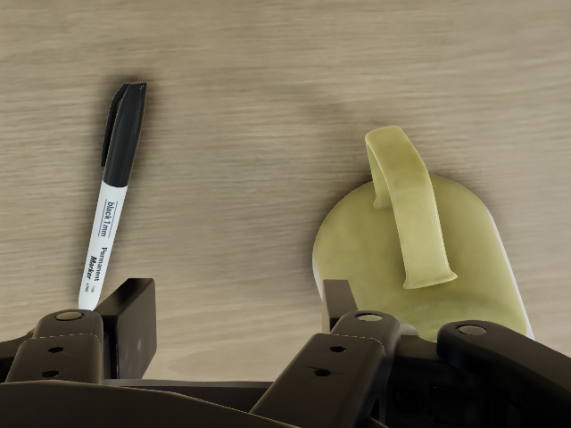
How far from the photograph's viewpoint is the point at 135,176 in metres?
0.292

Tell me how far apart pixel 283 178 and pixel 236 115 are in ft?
0.132

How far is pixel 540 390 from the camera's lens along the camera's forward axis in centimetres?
8.5

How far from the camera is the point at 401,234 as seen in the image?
217mm

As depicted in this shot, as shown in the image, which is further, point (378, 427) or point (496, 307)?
point (496, 307)

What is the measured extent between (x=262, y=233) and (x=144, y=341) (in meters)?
0.164

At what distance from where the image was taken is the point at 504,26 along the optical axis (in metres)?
0.258

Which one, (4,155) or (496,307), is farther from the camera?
(4,155)

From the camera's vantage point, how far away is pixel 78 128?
0.281 metres

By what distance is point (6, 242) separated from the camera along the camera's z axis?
12.22 inches

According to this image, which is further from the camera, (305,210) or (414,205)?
(305,210)

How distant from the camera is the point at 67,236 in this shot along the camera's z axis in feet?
1.012

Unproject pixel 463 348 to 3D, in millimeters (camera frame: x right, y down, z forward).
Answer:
(31, 24, 100)

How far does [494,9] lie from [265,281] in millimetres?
179

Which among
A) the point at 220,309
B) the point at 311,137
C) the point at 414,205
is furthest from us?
the point at 220,309

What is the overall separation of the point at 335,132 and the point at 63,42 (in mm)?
134

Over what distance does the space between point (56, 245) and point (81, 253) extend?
0.045ft

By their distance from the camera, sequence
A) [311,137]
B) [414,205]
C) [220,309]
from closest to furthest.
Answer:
[414,205]
[311,137]
[220,309]

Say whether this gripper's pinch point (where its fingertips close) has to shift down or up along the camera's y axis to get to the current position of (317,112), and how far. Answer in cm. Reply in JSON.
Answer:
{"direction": "up", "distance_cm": 7.7}

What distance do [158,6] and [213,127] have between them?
0.198 ft

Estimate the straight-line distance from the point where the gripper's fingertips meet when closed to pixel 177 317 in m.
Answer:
0.181

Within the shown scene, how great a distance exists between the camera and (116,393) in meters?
0.028

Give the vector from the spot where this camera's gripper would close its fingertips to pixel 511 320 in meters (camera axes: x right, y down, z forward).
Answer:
(0.099, 0.012, 0.054)

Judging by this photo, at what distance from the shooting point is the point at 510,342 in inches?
3.92

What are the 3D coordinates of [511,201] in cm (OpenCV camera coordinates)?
(11.8, -0.6, 29.8)

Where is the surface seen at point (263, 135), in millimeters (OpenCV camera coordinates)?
(-11, -39, 282)

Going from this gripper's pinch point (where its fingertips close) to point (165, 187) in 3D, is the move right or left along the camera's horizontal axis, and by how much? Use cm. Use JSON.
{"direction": "left", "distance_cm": 4.9}
